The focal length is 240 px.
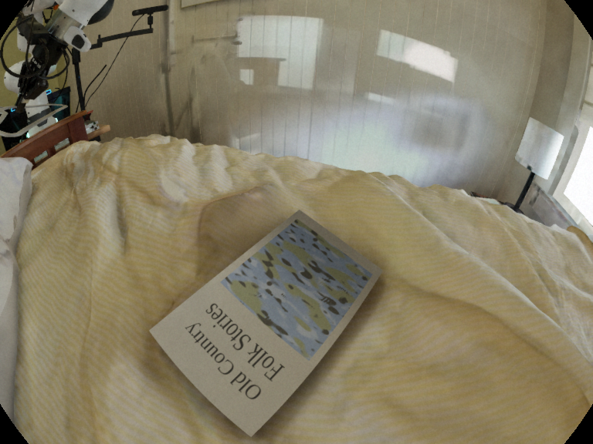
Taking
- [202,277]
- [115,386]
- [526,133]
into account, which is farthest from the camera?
[526,133]

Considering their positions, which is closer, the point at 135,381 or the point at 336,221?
the point at 135,381

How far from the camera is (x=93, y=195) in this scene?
11.06 inches

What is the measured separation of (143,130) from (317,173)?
6.473ft

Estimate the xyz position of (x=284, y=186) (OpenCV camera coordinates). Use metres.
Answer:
(-0.017, -0.052, 0.343)

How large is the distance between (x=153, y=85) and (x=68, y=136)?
1.171 m

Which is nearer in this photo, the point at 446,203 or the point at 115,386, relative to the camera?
the point at 115,386

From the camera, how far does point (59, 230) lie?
0.260 m

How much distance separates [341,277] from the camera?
22.5 cm

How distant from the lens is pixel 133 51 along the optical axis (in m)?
1.224

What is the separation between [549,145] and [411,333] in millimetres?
1191

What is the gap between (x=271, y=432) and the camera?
141 mm

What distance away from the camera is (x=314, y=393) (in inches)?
6.56

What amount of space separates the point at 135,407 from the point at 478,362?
277 mm

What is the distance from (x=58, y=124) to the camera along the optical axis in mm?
468

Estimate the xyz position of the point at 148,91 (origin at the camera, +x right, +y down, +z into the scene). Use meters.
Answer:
(-1.157, -1.024, 1.433)

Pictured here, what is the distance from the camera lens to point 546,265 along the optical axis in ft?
0.768

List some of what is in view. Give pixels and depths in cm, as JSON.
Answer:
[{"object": "bedside lamp", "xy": [539, 144], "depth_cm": 63.9}, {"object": "paperback book", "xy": [224, 328], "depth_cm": 17.4}]
